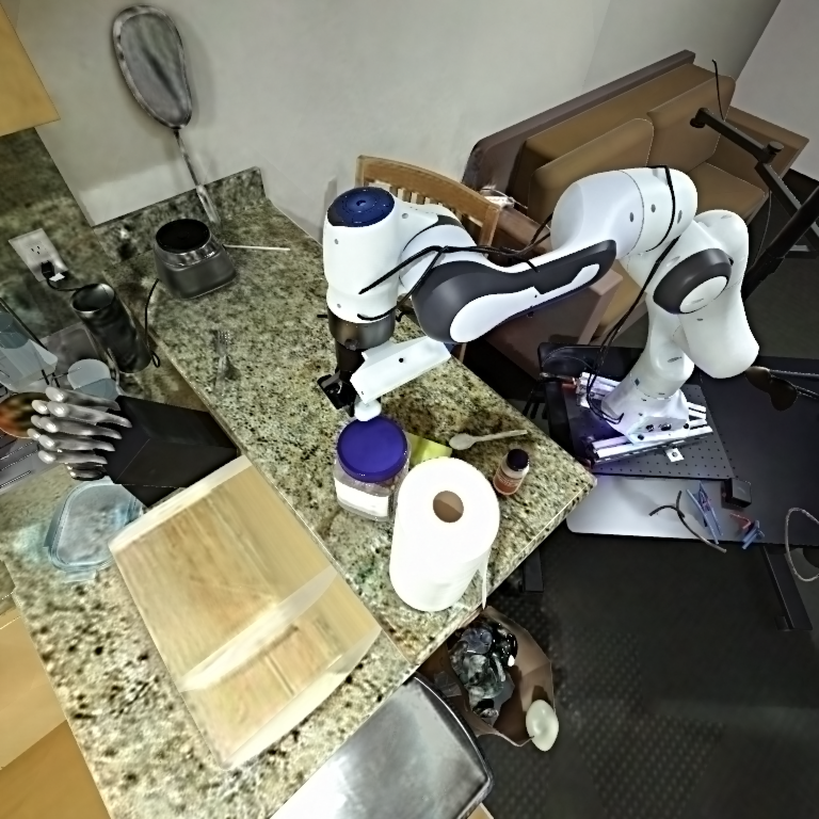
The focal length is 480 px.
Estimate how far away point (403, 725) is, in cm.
96.8
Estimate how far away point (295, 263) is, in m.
1.26
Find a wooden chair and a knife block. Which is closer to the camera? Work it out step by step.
Wooden chair: at (410, 181), depth ≈ 144.4 cm
Knife block: at (164, 439), depth ≈ 86.6 cm
Comparison: 86.6 < 144.4
Answer: knife block
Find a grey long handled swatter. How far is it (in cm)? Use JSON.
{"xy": [147, 31], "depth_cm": 97.3}
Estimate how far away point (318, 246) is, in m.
1.31
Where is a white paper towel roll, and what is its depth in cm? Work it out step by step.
Pixel: (467, 511)
Opposite edges: (393, 528), (494, 541)
Apparent size = √((494 - 393)² + (541 - 528)²) = 102 px
Physical size ≈ 13.8 cm
Depth = focal length · physical size / apparent size = 480 · 13.8 / 102 = 64.9 cm
